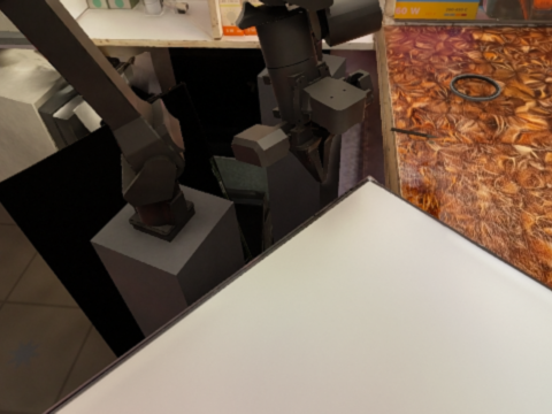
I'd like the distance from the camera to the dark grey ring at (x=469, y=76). Roughly 816 millimeters from the viewpoint.
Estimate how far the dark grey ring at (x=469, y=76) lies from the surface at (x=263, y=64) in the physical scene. I'd say 684 millimeters.
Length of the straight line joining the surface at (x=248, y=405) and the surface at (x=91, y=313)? My estimate is 900 millimeters.
